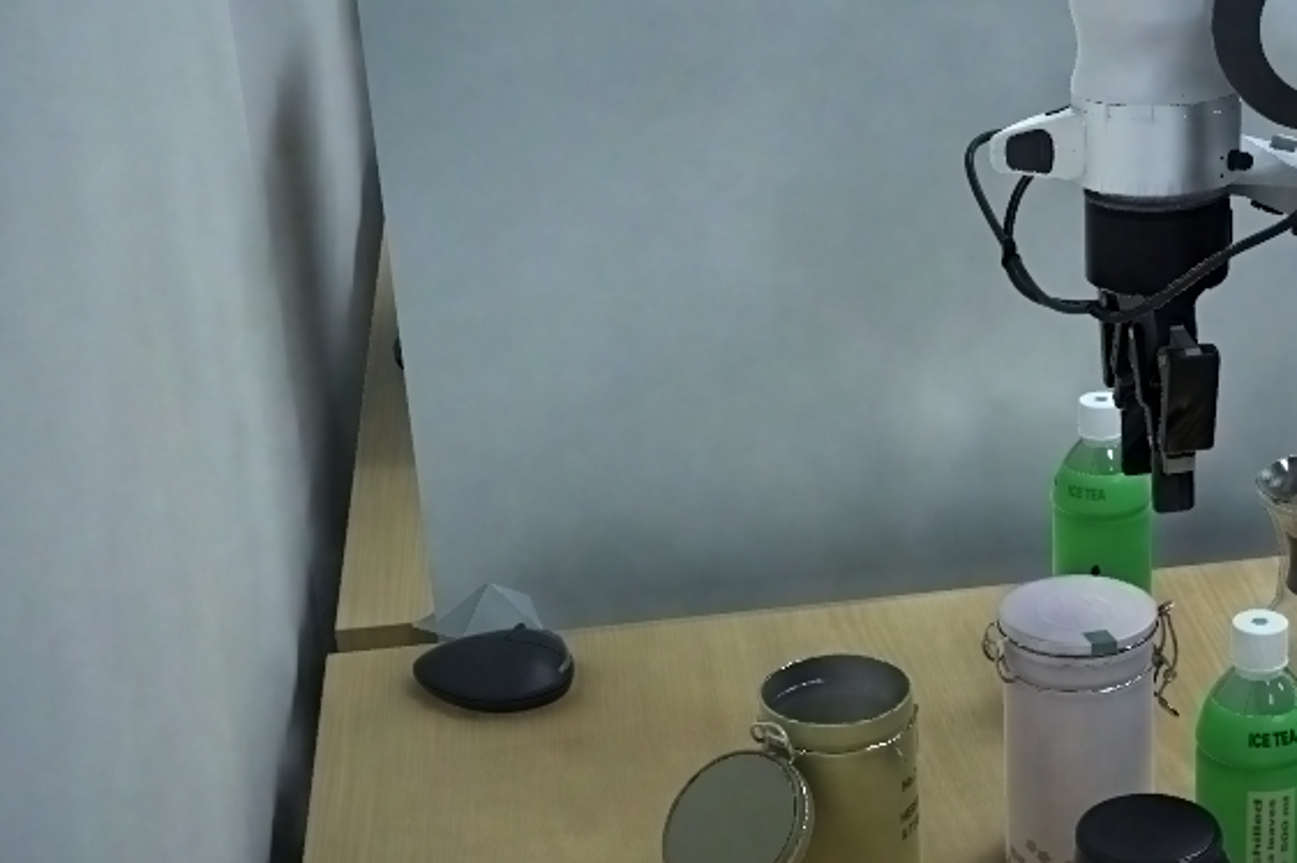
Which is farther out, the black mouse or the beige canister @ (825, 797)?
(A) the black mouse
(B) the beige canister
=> (A) the black mouse
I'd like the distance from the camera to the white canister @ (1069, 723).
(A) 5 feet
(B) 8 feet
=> (A) 5 feet
